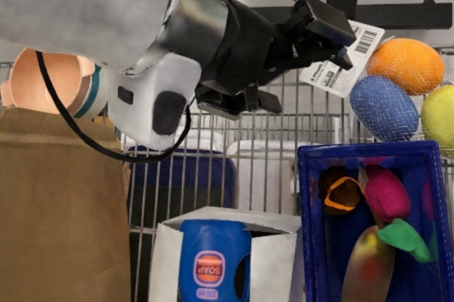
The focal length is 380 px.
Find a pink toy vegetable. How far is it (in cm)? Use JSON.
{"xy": [384, 185], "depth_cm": 38.9}
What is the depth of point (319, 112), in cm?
124.0
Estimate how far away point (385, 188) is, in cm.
38.7
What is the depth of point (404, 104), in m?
0.432
